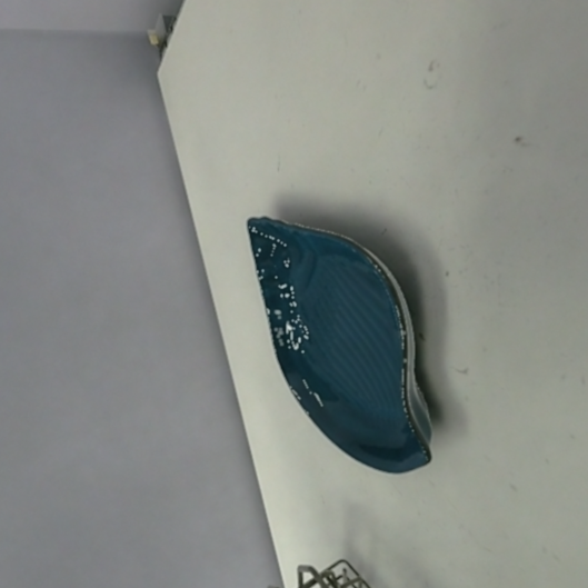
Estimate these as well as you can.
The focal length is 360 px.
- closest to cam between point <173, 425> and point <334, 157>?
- point <334, 157>
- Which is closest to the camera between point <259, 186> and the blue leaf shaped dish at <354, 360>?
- the blue leaf shaped dish at <354, 360>
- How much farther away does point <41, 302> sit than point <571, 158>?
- approximately 0.262 m
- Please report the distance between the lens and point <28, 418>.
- approximately 0.401 m
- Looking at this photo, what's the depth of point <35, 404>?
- approximately 0.405 m
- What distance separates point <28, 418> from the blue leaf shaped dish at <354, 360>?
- approximately 0.418 m
